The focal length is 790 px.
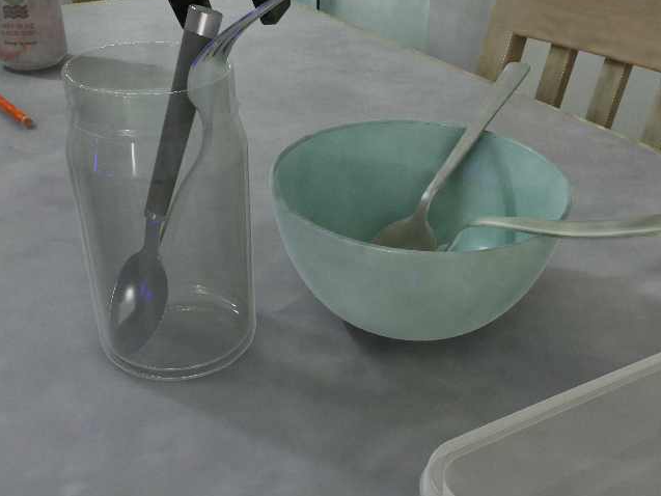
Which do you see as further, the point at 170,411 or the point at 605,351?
the point at 605,351

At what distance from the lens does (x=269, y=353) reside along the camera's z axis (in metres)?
0.389

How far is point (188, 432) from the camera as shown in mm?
341

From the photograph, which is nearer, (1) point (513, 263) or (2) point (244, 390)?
(1) point (513, 263)

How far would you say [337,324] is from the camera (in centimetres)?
41.1

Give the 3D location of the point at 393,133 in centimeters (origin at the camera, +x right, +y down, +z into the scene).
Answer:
(3.7, -6.5, 45.5)

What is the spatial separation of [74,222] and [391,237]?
8.05 inches

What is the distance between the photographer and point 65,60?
0.757 metres

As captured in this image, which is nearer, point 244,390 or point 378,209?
point 244,390

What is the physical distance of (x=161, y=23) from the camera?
2.860 feet

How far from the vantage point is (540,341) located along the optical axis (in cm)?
40.0

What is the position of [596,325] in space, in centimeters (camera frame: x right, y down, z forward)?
(14.3, 4.2, 41.3)

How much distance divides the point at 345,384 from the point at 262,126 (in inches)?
12.53

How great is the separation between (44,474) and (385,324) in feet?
0.518

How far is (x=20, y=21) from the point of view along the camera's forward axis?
70.1 centimetres

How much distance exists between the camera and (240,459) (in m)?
0.328

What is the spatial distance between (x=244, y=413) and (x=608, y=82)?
0.529 meters
